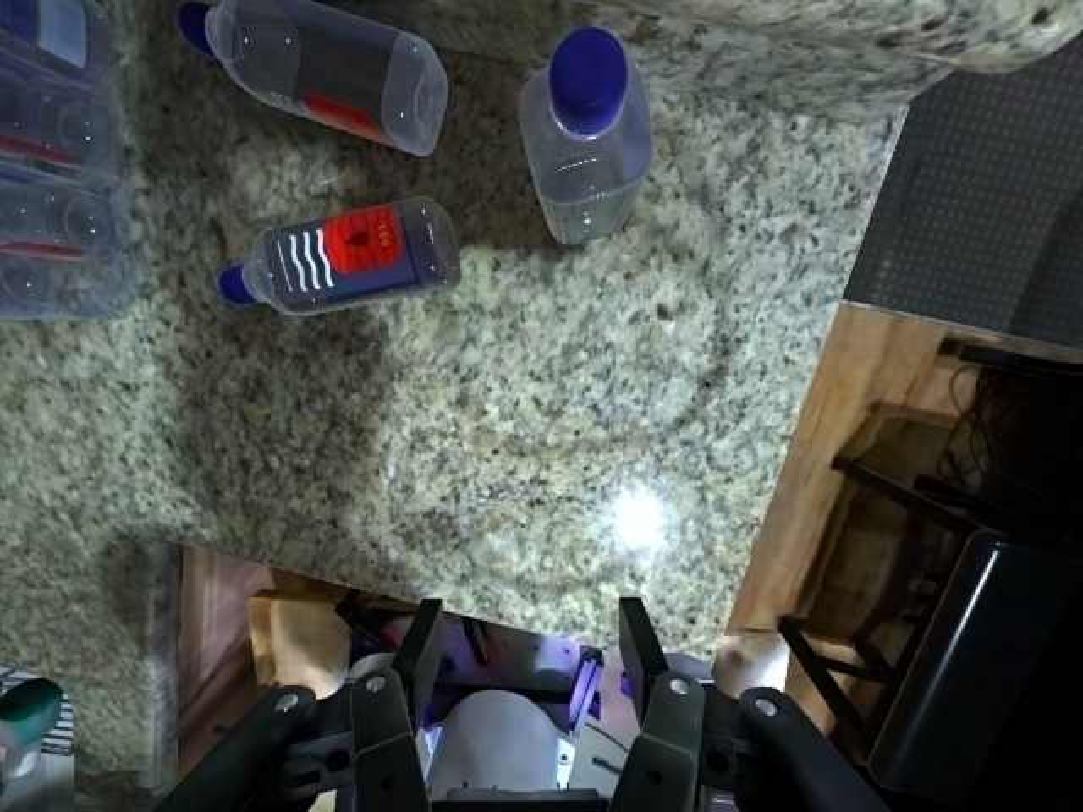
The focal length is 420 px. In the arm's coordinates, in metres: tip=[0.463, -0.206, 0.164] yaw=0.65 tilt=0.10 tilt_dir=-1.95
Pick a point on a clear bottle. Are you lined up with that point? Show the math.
Clear bottle: at (610, 180)
Where the gripper would land: (559, 442)
Gap right in the picture ≈ 0.028 m
Gap up in the picture ≈ 0.171 m
Picture right, in the arm's axes = (cos(yaw), sin(yaw)) = (cos(0.65), sin(0.65)) = (0.796, 0.605)
Picture up, in the arm's axes = (-sin(yaw), cos(yaw)) = (-0.605, 0.796)
Move = gap right × picture right + gap up × picture up = 0.028 × (0.796, 0.605) + 0.171 × (-0.605, 0.796) = (-0.081, 0.153) m
Target = tip + move = (0.463, -0.206) + (-0.081, 0.153) = (0.382, -0.053) m
Distance to move = √((-0.081)² + 0.153²) = 0.173 m
Lined up (within 0.02 m)? 0.173 ≥ 0.02, so no
